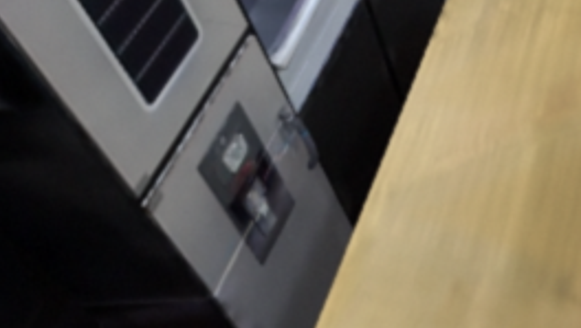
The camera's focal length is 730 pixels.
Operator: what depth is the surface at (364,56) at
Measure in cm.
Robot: 122.0 centimeters
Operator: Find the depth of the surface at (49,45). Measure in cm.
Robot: 64.4 centimeters
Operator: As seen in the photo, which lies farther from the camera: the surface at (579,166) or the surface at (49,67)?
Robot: the surface at (579,166)
